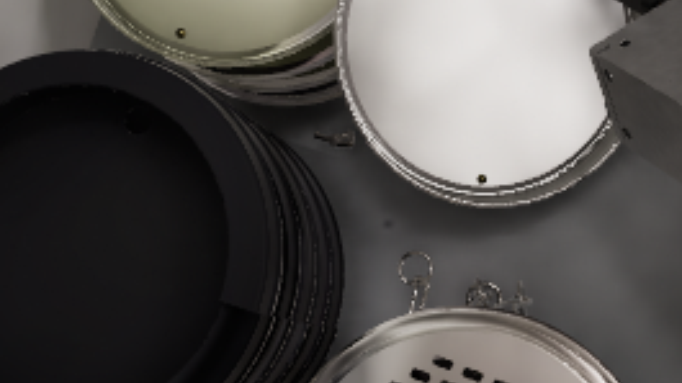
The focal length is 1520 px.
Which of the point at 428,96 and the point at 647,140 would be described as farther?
the point at 428,96

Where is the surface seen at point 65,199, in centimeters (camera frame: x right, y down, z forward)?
(-10.7, 0.3, 59.4)

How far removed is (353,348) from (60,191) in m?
0.129

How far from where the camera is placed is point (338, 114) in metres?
0.703

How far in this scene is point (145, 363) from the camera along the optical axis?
579 millimetres

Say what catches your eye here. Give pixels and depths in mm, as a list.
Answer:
- round slotted metal plate [459, 332]: 576 mm

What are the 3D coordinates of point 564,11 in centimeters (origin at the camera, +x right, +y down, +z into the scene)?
(9.9, -7.9, 66.7)

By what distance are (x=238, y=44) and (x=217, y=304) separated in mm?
136

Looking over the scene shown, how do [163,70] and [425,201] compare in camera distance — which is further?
[425,201]

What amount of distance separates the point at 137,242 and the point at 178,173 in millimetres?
31

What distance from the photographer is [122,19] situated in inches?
26.12

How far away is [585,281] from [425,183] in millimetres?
84

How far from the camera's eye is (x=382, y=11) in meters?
0.650

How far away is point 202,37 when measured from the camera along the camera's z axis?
26.05 inches

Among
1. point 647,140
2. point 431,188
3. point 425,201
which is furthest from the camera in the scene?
point 425,201

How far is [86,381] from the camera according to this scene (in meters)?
0.582

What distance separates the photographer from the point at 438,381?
1.879ft

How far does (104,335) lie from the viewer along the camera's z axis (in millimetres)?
583
